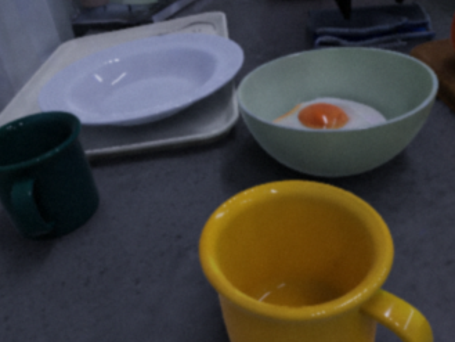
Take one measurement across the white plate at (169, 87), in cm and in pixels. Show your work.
True size ≈ 21.6 cm
Opposite edges: (38, 107), (243, 56)
Size in the image = √((243 - 38)² + (107 - 56)²) = 211 px
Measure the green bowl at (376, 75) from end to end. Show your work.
True size ≈ 11.8 cm
Opposite edges: (240, 112), (429, 112)
Size in the image = 429 - 240 = 189 px
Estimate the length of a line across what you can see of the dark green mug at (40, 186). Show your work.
True size ≈ 9.9 cm
Opposite edges: (18, 119), (58, 238)
Size in the image = √((58 - 18)² + (238 - 119)²) = 126 px
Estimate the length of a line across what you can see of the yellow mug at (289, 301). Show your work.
True size ≈ 7.4 cm
Opposite edges: (225, 325), (392, 263)
Size in the image = √((392 - 225)² + (325 - 263)²) = 178 px
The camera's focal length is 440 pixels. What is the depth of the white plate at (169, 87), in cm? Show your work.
Depth = focal length · true size / size in the image = 440 · 21.6 / 211 = 45.0 cm
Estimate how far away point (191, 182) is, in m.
0.355
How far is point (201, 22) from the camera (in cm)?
70.1
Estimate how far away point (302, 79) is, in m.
0.386
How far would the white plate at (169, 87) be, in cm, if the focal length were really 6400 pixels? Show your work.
Depth = focal length · true size / size in the image = 6400 · 21.6 / 211 = 655.2 cm
